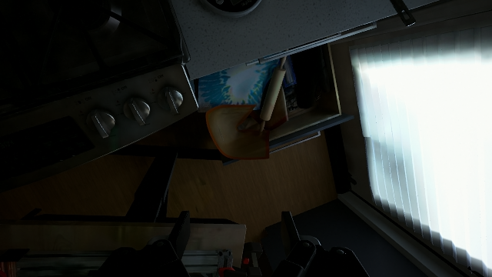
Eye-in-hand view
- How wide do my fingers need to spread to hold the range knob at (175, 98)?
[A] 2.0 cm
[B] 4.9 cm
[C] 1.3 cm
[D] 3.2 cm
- B
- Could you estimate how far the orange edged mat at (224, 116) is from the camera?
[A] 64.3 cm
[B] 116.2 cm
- B
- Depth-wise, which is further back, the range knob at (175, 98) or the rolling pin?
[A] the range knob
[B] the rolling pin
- B
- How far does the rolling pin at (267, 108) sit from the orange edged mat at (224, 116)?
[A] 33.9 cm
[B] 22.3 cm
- B
